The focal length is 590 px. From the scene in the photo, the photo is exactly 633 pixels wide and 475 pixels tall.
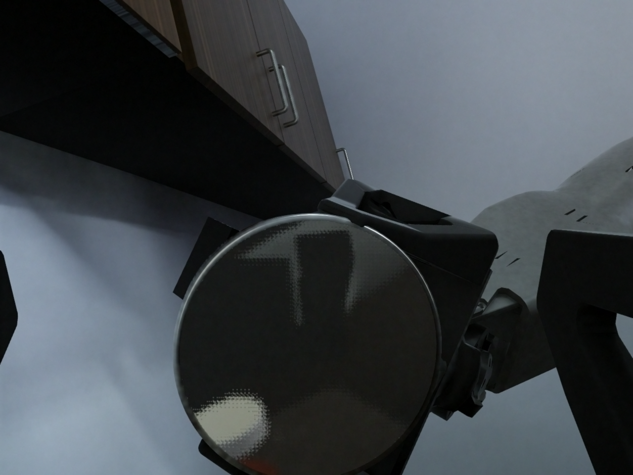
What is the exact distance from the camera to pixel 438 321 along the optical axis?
0.17 meters

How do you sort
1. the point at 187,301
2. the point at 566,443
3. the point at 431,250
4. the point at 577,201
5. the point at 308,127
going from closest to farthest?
1. the point at 187,301
2. the point at 431,250
3. the point at 577,201
4. the point at 308,127
5. the point at 566,443

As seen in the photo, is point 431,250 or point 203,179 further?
point 203,179

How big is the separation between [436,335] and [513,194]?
1.86m

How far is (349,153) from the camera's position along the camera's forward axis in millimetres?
2051

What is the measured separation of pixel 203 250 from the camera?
0.956 ft

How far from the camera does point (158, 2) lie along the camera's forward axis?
698 millimetres

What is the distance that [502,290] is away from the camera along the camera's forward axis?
35.3 cm

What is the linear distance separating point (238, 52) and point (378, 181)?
3.478 feet

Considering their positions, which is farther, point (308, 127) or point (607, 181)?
point (308, 127)

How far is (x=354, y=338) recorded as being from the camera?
169mm

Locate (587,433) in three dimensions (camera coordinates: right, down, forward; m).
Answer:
(0.038, 0.027, 0.083)

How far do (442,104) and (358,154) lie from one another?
328 mm

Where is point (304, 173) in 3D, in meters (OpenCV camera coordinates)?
(-0.031, -0.162, 1.515)

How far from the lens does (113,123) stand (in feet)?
3.01

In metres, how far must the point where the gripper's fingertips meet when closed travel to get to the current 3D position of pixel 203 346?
0.07

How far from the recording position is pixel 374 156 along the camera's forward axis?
2.03m

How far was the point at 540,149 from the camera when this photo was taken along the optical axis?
1.92m

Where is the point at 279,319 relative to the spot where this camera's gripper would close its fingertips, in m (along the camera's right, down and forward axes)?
(-0.004, 0.016, 0.066)

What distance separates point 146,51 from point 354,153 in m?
1.36

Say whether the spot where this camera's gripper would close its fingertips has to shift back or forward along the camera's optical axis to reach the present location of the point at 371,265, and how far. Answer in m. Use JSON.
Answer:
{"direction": "forward", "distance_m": 0.070}

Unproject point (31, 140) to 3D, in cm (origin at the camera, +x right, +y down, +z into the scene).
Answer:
(-43.2, -14.7, 90.0)

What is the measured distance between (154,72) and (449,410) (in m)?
0.64

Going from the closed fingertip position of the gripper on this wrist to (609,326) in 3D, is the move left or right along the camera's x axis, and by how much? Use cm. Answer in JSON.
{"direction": "right", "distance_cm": 4.9}

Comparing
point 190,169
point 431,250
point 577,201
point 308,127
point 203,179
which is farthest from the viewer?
point 308,127

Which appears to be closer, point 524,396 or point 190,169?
point 190,169

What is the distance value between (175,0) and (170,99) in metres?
0.14
